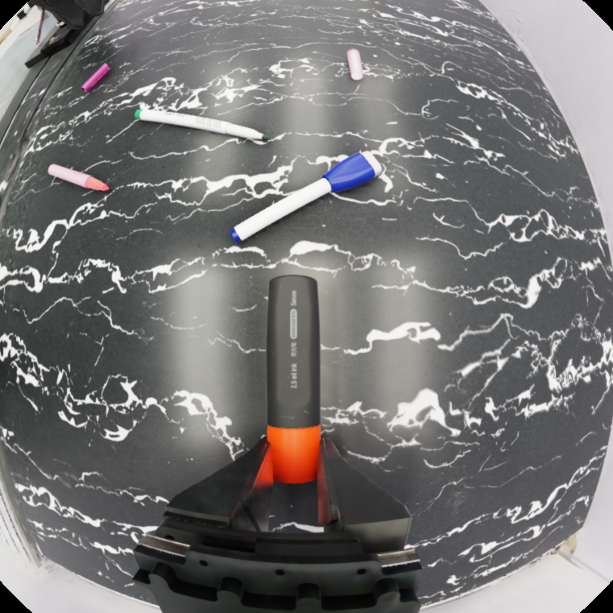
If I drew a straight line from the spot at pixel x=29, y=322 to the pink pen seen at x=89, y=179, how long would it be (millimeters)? 139 millimeters
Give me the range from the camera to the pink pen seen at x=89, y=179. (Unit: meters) 0.171 meters
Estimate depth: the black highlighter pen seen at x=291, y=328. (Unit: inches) 5.2 inches
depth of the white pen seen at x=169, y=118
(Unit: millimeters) 178 millimeters
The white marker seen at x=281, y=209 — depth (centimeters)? 17.2 centimeters
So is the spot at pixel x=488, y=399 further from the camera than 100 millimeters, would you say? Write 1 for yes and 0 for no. 1
